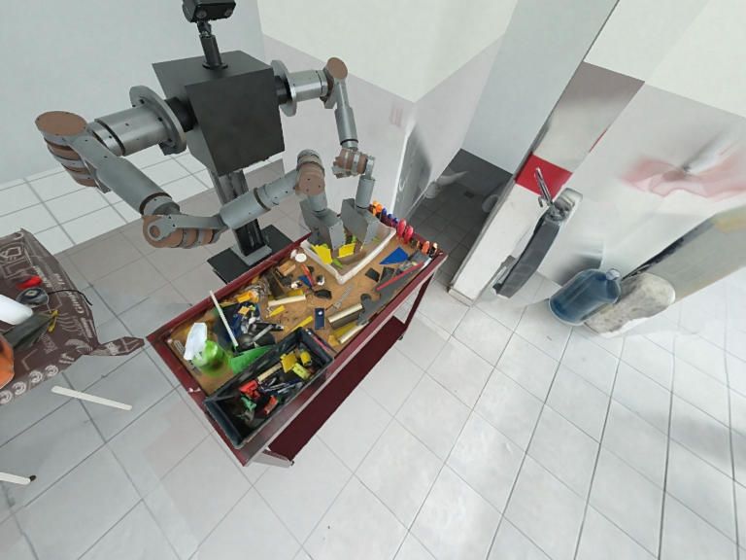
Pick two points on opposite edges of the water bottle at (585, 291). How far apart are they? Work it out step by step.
Physical size ≈ 29.1 cm
Edge pixels: (576, 276), (598, 311)
Size in pixels = sqrt((598 - 576)^2 + (311 - 276)^2) = 41 px
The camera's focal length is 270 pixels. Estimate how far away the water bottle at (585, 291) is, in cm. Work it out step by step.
Distance from the camera = focal length * physical size / size in pixels = 270 * 29.1 / 41 = 191.6 cm
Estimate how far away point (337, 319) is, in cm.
96.4
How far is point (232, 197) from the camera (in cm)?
136.3
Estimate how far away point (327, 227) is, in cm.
69.5
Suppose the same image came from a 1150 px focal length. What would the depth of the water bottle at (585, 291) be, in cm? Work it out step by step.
Distance from the camera = focal length * physical size / size in pixels = 1150 * 29.1 / 41 = 816.2 cm
